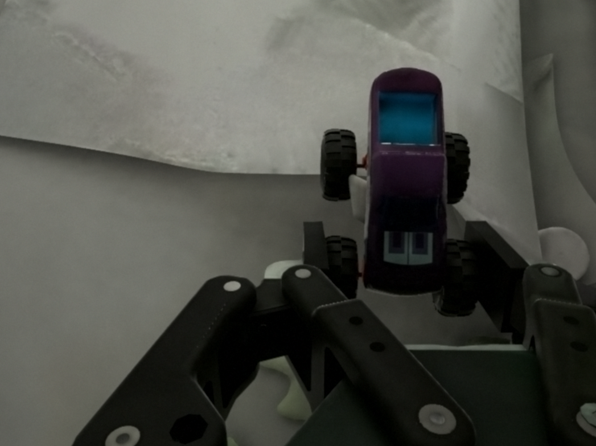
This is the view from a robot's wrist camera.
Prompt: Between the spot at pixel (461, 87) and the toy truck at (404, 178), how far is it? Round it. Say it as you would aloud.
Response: Ten centimetres.

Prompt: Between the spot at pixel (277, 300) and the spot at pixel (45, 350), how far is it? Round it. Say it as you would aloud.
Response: Seventeen centimetres.

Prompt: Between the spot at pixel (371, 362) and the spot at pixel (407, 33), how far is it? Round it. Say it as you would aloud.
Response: Nineteen centimetres.

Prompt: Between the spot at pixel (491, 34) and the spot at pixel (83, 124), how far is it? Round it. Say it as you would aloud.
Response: Twenty-two centimetres.

